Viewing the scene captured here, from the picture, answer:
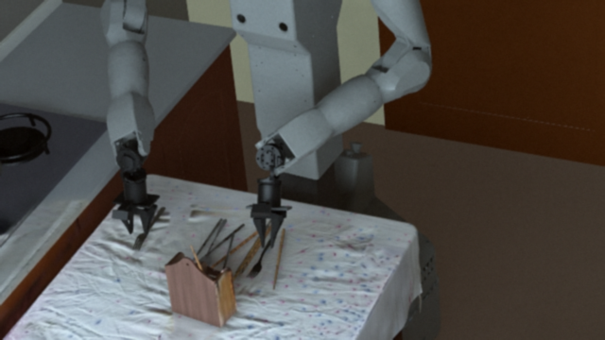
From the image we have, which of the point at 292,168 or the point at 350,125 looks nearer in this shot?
the point at 350,125

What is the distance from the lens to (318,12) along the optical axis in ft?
14.127

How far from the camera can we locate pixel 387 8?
4.183 metres

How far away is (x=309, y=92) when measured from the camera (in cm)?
438.2

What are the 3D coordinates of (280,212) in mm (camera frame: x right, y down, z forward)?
(-54, 102, 4174)

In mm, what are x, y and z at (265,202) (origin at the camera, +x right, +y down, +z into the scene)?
(-89, 78, 4092)

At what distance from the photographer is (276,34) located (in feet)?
13.933

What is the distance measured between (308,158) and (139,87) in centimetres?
49.1

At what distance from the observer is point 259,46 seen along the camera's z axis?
172.40 inches

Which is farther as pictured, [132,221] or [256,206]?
[132,221]

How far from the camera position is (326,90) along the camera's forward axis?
444.6 centimetres

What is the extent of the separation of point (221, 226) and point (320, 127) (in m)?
0.439

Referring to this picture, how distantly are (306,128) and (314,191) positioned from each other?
0.474m

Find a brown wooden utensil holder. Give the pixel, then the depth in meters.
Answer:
(212,296), 4.046 meters

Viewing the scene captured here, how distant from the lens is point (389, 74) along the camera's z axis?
4233 millimetres

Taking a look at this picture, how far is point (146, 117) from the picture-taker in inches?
169.99

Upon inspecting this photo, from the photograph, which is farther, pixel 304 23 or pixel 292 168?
pixel 292 168

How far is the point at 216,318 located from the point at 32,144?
2.969ft
